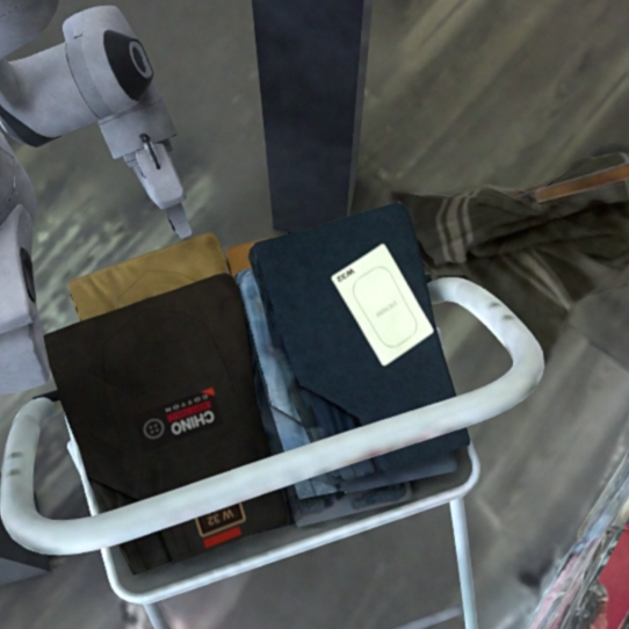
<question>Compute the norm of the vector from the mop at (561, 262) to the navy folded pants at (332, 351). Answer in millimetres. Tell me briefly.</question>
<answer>Close to 973mm.</answer>
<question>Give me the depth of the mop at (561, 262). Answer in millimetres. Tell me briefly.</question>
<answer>1847mm, roughly.</answer>
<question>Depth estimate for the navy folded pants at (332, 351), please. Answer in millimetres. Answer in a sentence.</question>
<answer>I'd say 995mm.</answer>
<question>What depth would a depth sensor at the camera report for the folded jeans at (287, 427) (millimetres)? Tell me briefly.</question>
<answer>About 1001mm from the camera.</answer>
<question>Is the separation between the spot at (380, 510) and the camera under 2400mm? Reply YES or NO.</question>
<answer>YES</answer>
